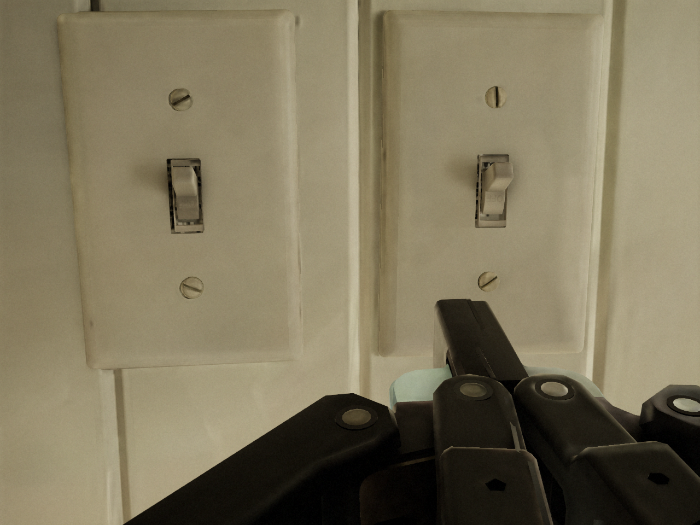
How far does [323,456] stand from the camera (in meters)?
0.11

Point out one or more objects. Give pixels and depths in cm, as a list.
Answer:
- light switch toggle [490,184]: 26.2 cm

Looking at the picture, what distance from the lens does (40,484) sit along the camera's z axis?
280 millimetres

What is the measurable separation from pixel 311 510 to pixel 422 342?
155mm

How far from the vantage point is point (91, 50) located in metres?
0.25

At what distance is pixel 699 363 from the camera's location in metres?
0.29

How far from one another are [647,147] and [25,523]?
0.25 metres

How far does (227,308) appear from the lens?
27.2 centimetres

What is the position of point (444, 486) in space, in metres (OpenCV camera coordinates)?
(0.011, 0.026, 0.096)

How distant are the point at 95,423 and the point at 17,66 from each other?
0.12 m

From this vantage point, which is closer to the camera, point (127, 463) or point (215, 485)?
point (215, 485)

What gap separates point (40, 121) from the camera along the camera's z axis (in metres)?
0.26

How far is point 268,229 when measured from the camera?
0.880 feet

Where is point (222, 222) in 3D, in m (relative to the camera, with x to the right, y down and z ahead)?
(-0.041, -0.013, 0.266)

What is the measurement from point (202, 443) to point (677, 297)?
17.2cm

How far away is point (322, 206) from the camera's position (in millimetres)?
272

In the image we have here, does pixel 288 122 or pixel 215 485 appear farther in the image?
pixel 288 122

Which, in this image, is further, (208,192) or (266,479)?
(208,192)
